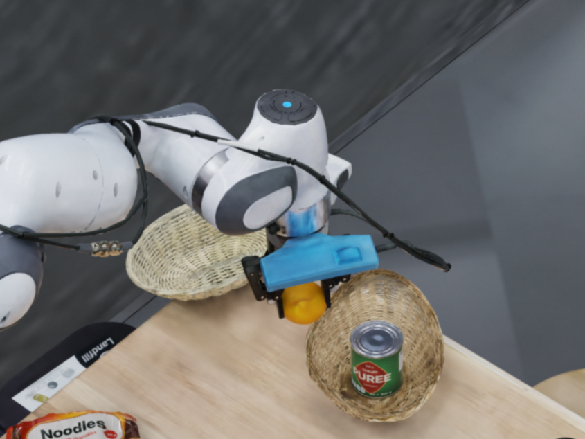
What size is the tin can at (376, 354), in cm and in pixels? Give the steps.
Real size ≈ 10.0 cm
Edges: (376, 319), (376, 399)
Size in the image = 399 − 319 = 80 px
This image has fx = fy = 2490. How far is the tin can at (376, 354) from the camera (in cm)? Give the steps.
Distance from the camera = focal length × real size / size in the image = 2490 × 10.0 / 80 = 311.2 cm
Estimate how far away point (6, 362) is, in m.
4.622
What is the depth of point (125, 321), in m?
4.668
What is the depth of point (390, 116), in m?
4.995
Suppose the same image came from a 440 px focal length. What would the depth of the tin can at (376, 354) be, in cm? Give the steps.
Distance from the camera = focal length × real size / size in the image = 440 × 10.0 / 80 = 55.0 cm
